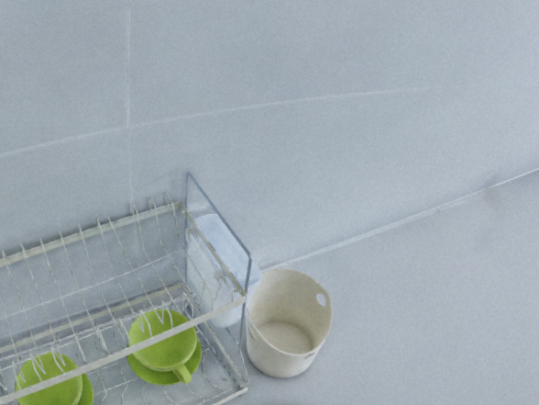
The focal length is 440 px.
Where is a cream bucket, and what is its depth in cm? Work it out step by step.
Position in the image: (299, 321)
Edges: (262, 371), (308, 276)
Size in the image = √((308 − 262)² + (371 − 276)²) = 106 px
Real size ≈ 18.9 cm
Distance from the camera = focal length × real size / size in the image = 440 × 18.9 / 106 = 78.5 cm
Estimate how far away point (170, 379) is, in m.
0.639
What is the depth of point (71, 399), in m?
0.554
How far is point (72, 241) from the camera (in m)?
0.557
